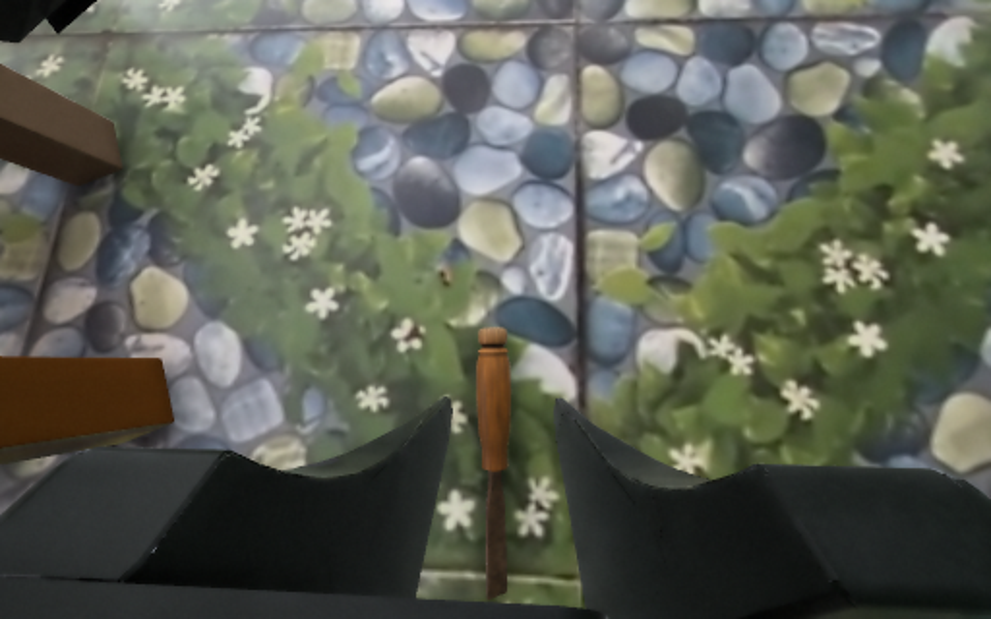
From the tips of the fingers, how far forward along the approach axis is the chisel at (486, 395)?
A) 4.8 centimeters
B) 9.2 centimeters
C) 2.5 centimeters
C)
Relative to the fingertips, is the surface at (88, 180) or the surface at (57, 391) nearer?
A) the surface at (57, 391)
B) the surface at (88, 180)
A)
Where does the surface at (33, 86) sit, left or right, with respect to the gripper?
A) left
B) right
A)
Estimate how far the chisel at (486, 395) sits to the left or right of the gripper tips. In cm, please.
Left by 0.9 centimeters.
